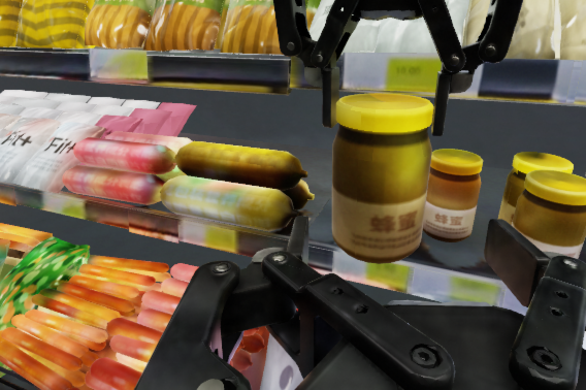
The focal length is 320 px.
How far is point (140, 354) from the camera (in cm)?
46.3
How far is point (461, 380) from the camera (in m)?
0.069
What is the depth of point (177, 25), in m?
0.394
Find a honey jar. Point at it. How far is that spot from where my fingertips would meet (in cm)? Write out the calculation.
Where the fingertips would meet: at (393, 223), depth ≈ 16.9 cm
Honey jar: at (362, 153), depth ≈ 19.9 cm
Ahead = object depth − fingertip depth = 19.9 − 16.9 = 3.0 cm
Right of the fingertips ≈ -1.3 cm
Down from the fingertips ≈ -3.8 cm
Distance = √(ahead² + right² + down²) = √(3.0² + (-1.3)² + (-3.8)²) = 5.0 cm
